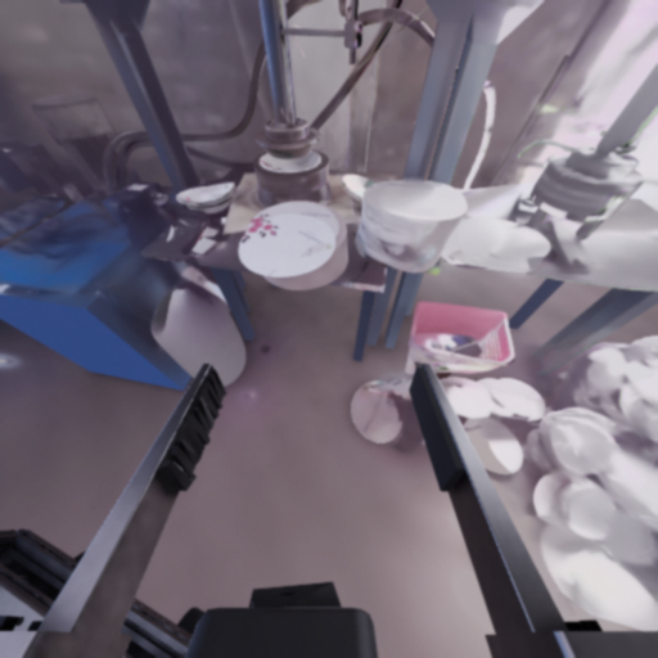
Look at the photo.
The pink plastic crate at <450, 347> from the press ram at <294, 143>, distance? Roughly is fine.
84 cm

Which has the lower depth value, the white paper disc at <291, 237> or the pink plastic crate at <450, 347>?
The white paper disc

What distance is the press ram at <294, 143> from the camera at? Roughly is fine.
58 cm

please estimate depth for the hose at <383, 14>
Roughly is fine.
51 cm

